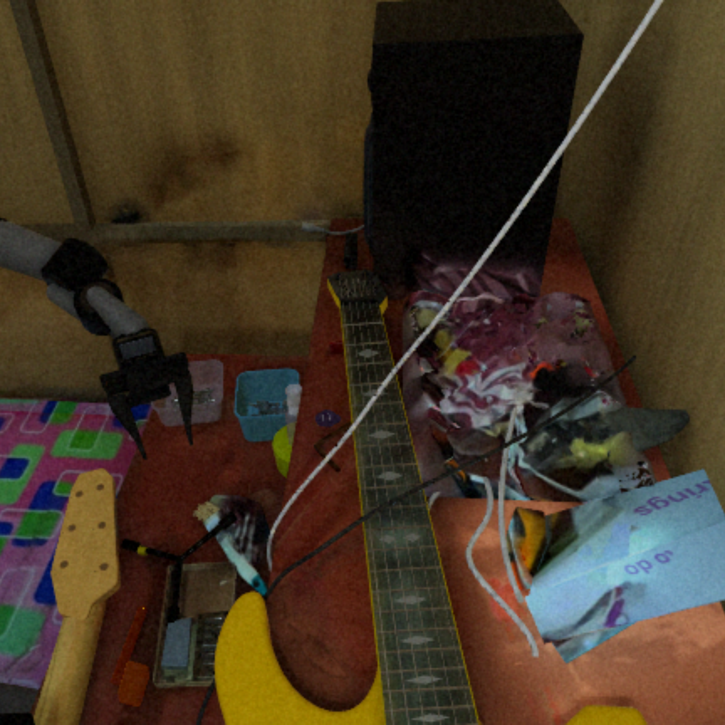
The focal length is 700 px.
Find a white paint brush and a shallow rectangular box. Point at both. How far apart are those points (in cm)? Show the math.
White paint brush: at (250, 578), depth ≈ 88.2 cm
Shallow rectangular box: at (195, 599), depth ≈ 87.3 cm
Offset across the image ≈ 7.2 cm
Depth offset = 88.2 - 87.3 = 0.9 cm
Straight-line distance = √(offset across the image² + depth offset²) = √(7.2² + 0.9²) = 7.3 cm
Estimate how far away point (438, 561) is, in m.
0.517
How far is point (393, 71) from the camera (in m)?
0.716
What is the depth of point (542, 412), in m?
0.674
